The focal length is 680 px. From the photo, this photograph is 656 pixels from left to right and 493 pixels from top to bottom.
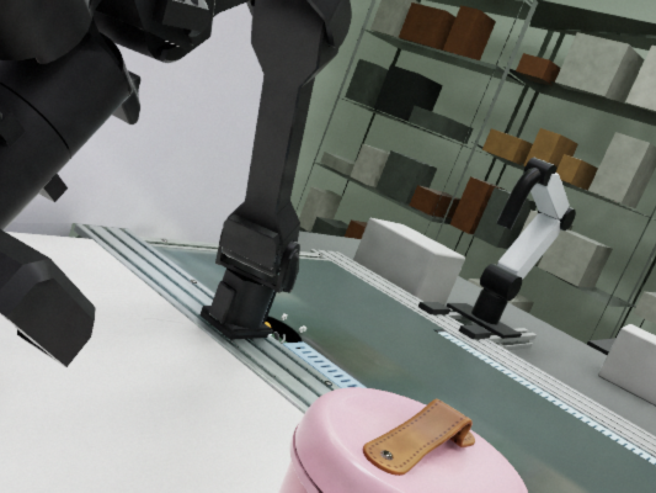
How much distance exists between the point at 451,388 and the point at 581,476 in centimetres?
18.6

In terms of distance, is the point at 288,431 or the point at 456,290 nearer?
the point at 288,431

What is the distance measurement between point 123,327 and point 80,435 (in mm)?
209

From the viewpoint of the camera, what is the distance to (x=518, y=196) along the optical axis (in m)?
1.18

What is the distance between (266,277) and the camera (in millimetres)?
774

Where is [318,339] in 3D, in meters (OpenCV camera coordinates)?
(-0.013, 0.120, 0.879)

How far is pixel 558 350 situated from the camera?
145.6 centimetres

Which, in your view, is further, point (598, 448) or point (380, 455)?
point (598, 448)

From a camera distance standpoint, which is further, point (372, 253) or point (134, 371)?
point (372, 253)

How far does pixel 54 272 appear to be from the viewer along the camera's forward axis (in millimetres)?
260

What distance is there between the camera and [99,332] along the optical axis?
0.67 m

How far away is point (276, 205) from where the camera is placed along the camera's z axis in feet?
2.30

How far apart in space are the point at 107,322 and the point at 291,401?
20.5 centimetres

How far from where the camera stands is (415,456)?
0.29m

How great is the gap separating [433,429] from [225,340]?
47.8 cm

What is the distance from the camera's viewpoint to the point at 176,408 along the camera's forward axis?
0.58 m

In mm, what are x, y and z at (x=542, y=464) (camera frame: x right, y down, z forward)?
(240, 244, 769)
